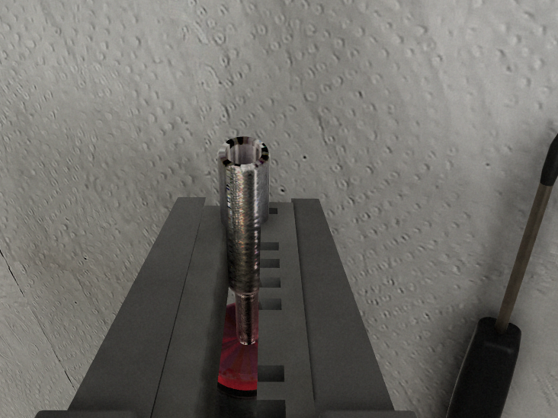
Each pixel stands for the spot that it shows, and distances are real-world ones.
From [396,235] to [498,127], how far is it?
0.028m

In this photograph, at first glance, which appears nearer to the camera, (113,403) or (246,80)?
(113,403)

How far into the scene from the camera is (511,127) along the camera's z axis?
9.9cm

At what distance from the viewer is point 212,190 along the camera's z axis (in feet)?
0.425

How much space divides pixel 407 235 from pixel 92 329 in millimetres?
96

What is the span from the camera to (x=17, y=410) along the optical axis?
0.682 feet

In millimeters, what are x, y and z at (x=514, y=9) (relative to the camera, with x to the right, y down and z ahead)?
(34, -29, 91)

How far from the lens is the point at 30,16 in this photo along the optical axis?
0.420 feet

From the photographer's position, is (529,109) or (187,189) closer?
(529,109)

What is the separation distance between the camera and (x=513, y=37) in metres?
0.092

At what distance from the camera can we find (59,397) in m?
0.194

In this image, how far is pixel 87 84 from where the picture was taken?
13.0cm

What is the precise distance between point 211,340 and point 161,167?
8.2cm

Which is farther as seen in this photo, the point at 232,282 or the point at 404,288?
the point at 404,288

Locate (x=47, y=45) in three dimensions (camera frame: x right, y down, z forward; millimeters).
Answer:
(-48, -34, 130)

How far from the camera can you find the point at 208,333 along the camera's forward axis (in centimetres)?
5.2

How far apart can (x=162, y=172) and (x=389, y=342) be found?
0.195 ft
